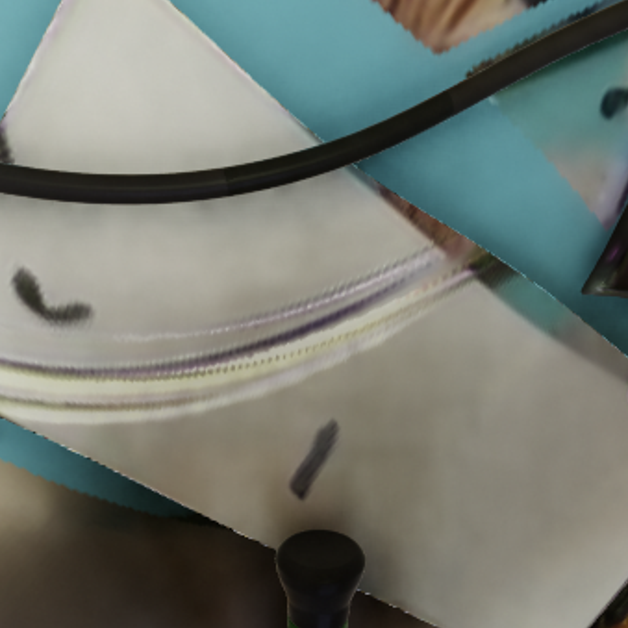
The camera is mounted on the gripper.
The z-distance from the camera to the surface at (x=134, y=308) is 9.3 cm.
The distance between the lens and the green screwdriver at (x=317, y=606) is 8.2 cm.
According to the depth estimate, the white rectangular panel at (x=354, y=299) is 10.0 cm from the camera.
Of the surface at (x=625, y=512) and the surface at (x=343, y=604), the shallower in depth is the surface at (x=343, y=604).
